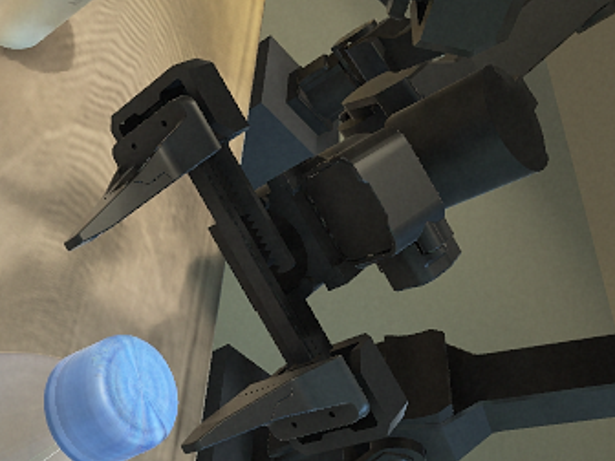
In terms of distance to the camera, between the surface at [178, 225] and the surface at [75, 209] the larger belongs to the surface at [178, 225].
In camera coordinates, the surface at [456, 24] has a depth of 232 mm.
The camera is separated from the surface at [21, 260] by 479 mm.
